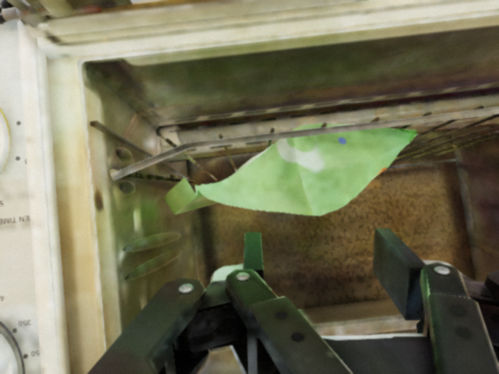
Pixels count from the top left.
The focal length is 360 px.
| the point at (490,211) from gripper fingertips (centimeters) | 21.2 |
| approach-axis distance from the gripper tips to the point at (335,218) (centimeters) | 16.0 |
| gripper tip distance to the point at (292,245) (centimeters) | 16.7 |
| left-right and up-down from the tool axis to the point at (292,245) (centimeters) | 0.9 to the right and 6.9 down |
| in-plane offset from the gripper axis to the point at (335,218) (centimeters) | 4.9 to the right and 4.6 down |
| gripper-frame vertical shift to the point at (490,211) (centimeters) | 2.8 down |
